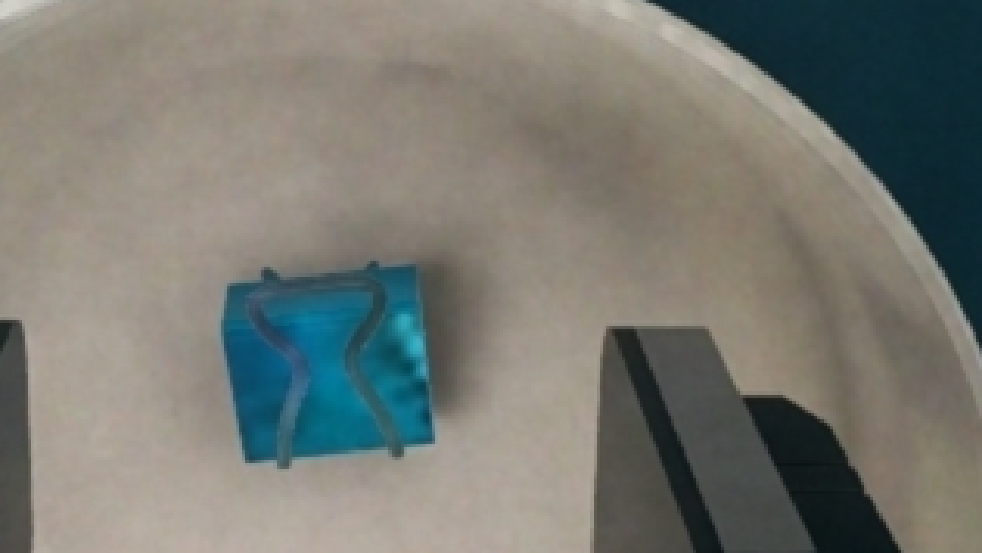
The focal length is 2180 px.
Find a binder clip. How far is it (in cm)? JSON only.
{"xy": [334, 396], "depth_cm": 22.2}
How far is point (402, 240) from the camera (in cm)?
22.8
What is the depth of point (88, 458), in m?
0.234
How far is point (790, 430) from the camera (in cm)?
14.3
